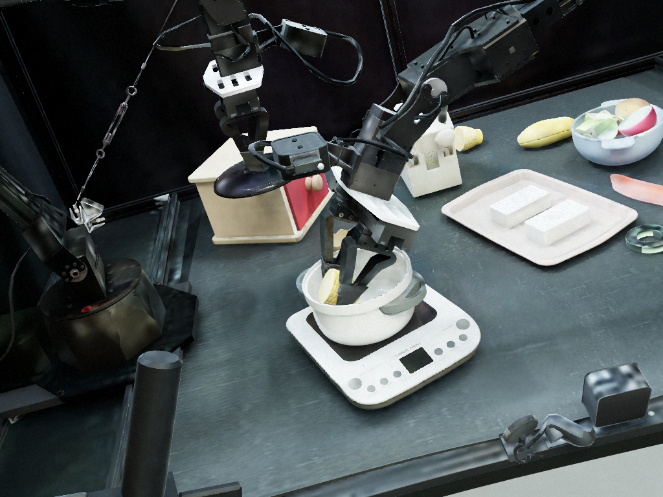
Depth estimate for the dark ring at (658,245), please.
about 79.8 cm

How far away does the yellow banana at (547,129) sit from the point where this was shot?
about 107.5 cm

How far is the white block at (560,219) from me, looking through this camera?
about 86.6 cm

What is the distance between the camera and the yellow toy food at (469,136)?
about 113.4 cm

